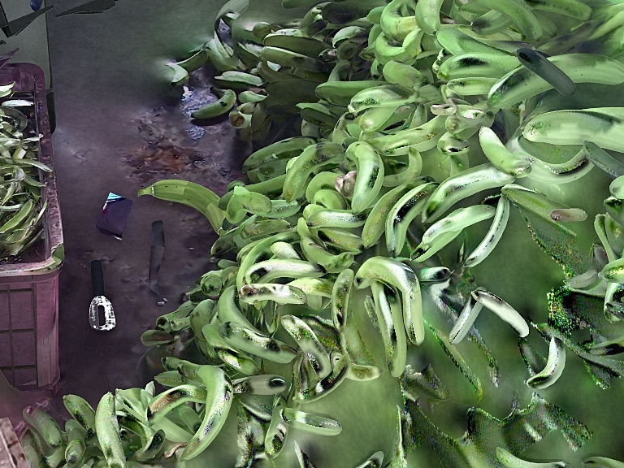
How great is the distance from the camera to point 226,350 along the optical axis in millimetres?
3034

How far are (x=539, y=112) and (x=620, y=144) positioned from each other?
161mm

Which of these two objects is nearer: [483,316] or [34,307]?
[483,316]

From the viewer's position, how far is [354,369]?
2956 mm

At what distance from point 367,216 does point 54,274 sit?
1.570 ft

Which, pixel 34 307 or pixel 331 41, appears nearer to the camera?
pixel 34 307

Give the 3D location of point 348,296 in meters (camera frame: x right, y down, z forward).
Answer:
(0.052, 0.091, 2.966)

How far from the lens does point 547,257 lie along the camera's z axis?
2873mm

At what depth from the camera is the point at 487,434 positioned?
2.863m

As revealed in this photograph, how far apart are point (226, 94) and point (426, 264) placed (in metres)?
0.976

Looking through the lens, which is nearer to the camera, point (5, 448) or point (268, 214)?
point (5, 448)

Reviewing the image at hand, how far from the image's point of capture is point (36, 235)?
313.1 centimetres

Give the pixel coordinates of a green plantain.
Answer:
(197, 199)

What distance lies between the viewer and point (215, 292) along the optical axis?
10.386ft

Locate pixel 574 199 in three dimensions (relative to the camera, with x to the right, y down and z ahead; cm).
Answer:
(36.7, -4.8, 287.3)

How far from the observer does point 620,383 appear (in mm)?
2808

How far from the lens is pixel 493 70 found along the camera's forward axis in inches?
117.73

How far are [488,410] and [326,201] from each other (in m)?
0.446
